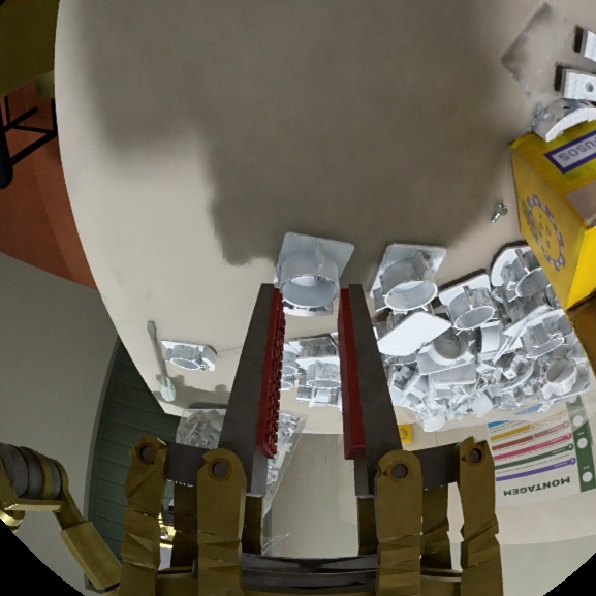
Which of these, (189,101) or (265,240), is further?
(265,240)

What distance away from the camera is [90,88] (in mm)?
54

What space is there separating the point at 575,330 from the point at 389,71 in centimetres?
11.0

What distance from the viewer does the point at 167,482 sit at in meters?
1.373

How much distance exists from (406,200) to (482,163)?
1.29 inches

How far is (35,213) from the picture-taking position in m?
1.081

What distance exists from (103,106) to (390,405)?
4.99 inches

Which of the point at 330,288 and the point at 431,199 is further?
the point at 330,288

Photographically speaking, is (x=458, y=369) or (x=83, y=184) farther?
(x=458, y=369)

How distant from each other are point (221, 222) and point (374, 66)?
0.257 feet

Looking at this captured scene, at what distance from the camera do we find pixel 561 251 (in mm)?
60

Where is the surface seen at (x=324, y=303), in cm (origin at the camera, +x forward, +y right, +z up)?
(12.5, 1.2, -0.2)

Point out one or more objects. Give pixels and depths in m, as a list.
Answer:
- white clip (574, 88): 0.036 m
- stool (21, 156): 0.461 m
- open yellow screw box (585, 192): 0.041 m

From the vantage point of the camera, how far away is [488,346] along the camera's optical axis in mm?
142

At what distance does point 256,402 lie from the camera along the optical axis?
7.1cm

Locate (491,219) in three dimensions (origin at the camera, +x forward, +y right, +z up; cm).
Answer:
(9.3, 8.0, 3.0)

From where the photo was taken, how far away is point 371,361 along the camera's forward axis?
78 millimetres

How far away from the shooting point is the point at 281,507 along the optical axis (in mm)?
1331
